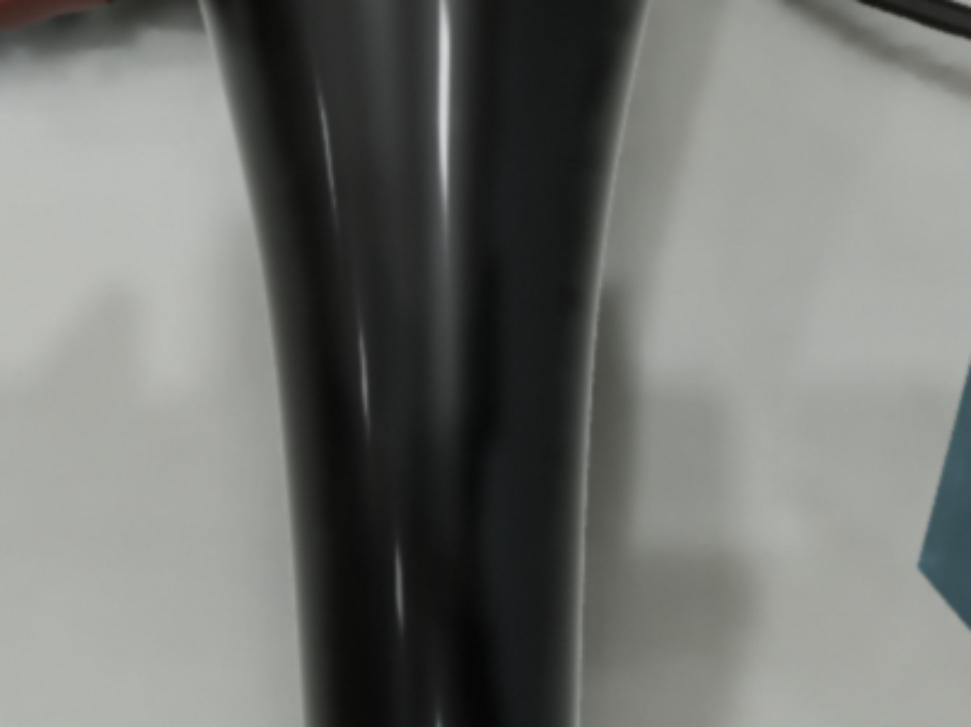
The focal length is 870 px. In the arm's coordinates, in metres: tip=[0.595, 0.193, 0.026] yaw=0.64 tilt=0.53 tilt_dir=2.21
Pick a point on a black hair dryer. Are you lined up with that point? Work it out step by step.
Black hair dryer: at (503, 37)
Spot straight below the gripper: (446, 447)
Offset right in the image ≈ 0.007 m
Offset up in the image ≈ 0.051 m
Image right, in the arm's axes = (cos(yaw), sin(yaw)) = (cos(0.64), sin(0.64)) = (0.802, 0.597)
Image up, in the arm's axes = (-sin(yaw), cos(yaw)) = (-0.597, 0.802)
Move = offset right × image right + offset up × image up = 0.007 × (0.802, 0.597) + 0.051 × (-0.597, 0.802) = (-0.025, 0.045) m
Goal = tip + move = (0.595, 0.193) + (-0.025, 0.045) = (0.570, 0.238) m
Length of the move = √((-0.025)² + 0.045²) = 0.051 m
Lined up (within 0.02 m)? 0.051 ≥ 0.02, so no
